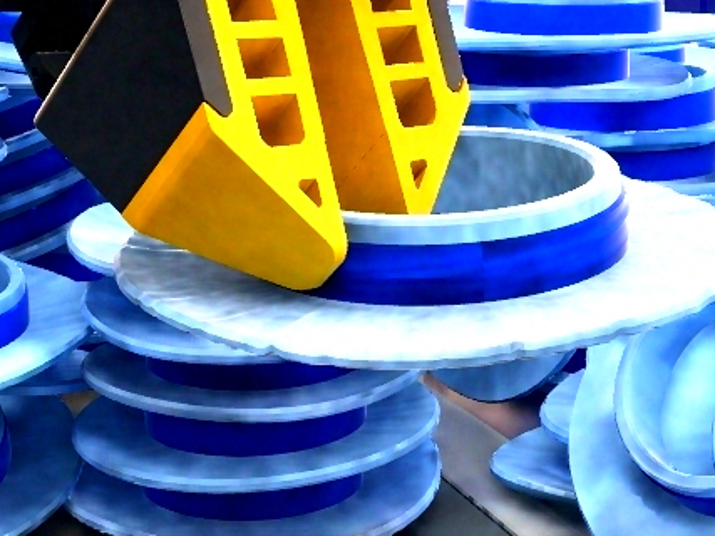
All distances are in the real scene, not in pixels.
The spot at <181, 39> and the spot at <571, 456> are 11.3 inches apart.
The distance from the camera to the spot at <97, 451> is 22.6 inches.
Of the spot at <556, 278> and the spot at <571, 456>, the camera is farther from the spot at <571, 456>.
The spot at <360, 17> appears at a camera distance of 12.5 inches.
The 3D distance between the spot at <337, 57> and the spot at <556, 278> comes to 2.4 inches.
